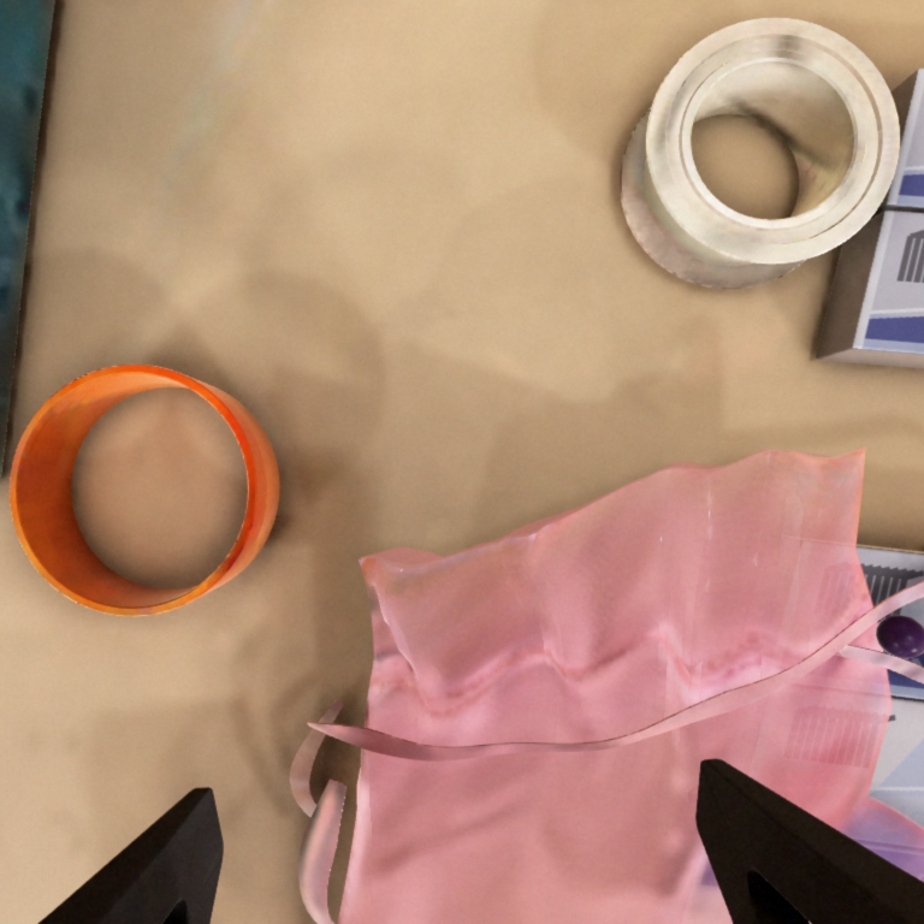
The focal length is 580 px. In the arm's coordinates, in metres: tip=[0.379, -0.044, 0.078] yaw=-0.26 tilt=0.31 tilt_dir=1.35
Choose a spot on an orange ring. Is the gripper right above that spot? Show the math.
Orange ring: at (53, 529)
Spot straight below the gripper: (449, 726)
Error right in the picture ≈ -0.091 m
Error up in the picture ≈ 0.047 m
Picture right, in the arm's axes = (cos(yaw), sin(yaw)) = (cos(-0.26), sin(-0.26)) = (0.966, -0.257)
Picture up, in the arm's axes = (-sin(yaw), cos(yaw)) = (0.257, 0.966)
Move = error right · picture right + error up · picture up = -0.091 · (0.966, -0.257) + 0.047 · (0.257, 0.966) = (-0.076, 0.069) m
New position = tip + move = (0.379, -0.044) + (-0.076, 0.069) = (0.303, 0.025) m
Distance to move = √((-0.076)² + 0.069²) = 0.103 m
Lined up (within 0.02 m)? 0.103 ≥ 0.02, so no
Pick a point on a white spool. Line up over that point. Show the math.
White spool: at (770, 84)
Spot straight below the gripper: (449, 726)
Error right in the picture ≈ 0.083 m
Error up in the picture ≈ 0.139 m
Picture right, in the arm's axes = (cos(yaw), sin(yaw)) = (cos(-0.26), sin(-0.26)) = (0.966, -0.257)
Picture up, in the arm's axes = (-sin(yaw), cos(yaw)) = (0.257, 0.966)
Move = error right · picture right + error up · picture up = 0.083 · (0.966, -0.257) + 0.139 · (0.257, 0.966) = (0.116, 0.113) m
New position = tip + move = (0.379, -0.044) + (0.116, 0.113) = (0.495, 0.069) m
Distance to move = √(0.116² + 0.113²) = 0.162 m
Lined up to begin with (within 0.02 m)? 0.162 ≥ 0.02, so no
